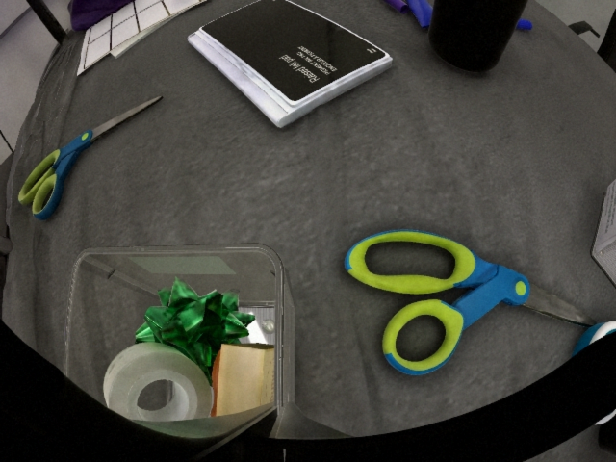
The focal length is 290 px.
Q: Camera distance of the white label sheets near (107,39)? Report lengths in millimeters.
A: Around 311 millimeters.
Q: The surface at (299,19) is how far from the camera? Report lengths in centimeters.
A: Around 24.0 centimeters.
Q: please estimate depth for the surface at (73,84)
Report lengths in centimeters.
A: Around 27.8 centimeters.
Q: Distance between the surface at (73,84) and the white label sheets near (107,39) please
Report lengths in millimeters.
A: Around 103 millimeters.
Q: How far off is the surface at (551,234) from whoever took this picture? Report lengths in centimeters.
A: Around 16.4 centimeters.
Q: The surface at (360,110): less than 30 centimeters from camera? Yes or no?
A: Yes.
